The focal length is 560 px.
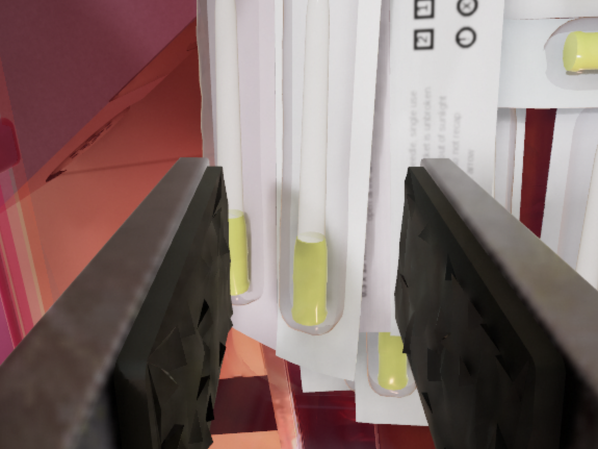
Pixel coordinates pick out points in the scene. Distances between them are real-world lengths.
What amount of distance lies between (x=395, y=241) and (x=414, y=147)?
19 millimetres

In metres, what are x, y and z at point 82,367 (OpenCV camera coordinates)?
(-0.013, 0.009, 0.034)

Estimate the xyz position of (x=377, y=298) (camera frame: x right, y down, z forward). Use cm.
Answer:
(1.6, 1.5, 11.6)

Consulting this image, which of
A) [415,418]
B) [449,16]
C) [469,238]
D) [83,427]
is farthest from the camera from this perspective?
[415,418]

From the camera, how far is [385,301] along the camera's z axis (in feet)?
0.38

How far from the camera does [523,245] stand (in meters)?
0.05

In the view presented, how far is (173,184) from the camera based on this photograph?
0.06 meters

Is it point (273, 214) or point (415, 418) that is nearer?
point (273, 214)

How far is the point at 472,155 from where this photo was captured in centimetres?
10.0

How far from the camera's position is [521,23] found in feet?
0.35

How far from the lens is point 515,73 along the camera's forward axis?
4.10 inches

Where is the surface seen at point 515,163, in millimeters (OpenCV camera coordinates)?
(46, -13, 118)

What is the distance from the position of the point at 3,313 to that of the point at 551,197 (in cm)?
10.1

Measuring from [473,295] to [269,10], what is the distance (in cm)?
6.7

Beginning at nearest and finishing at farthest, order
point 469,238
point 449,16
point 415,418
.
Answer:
1. point 469,238
2. point 449,16
3. point 415,418

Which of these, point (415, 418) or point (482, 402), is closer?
point (482, 402)

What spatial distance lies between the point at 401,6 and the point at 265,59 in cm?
2.5

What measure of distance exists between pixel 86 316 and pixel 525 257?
0.116ft

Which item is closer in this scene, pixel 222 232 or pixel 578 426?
pixel 578 426

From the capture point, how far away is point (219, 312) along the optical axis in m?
0.07

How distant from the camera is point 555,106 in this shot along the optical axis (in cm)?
10.3

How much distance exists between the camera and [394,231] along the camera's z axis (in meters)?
0.11

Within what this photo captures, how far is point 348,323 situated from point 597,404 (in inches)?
3.12
